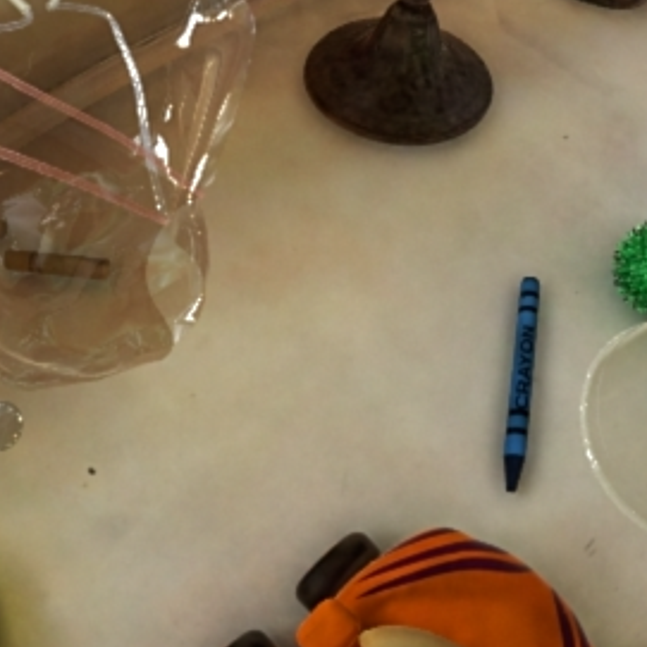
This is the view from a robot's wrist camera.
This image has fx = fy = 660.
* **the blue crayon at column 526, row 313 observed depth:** 9.4 inches
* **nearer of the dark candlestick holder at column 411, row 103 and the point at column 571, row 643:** the point at column 571, row 643
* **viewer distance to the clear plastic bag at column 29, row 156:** 5.9 inches
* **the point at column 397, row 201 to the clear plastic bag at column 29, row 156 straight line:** 6.4 inches
